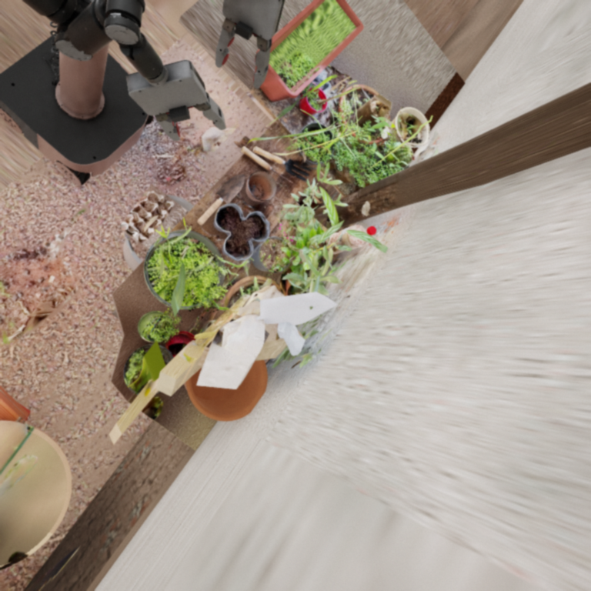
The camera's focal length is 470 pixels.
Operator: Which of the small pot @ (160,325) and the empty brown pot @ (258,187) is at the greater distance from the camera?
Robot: The empty brown pot, I'd say.
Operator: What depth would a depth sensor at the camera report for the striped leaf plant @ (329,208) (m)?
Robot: About 1.62 m.
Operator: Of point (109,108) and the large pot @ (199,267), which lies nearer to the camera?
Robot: The large pot @ (199,267), by the look of it.
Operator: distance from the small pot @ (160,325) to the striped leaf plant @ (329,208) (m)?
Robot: It comes to 0.69 m.
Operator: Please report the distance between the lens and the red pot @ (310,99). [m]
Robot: Looks like 1.84 m.
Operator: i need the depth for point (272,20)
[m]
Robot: Close to 1.19 m.
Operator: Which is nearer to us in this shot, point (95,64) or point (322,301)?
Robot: It looks like point (322,301) is nearer.
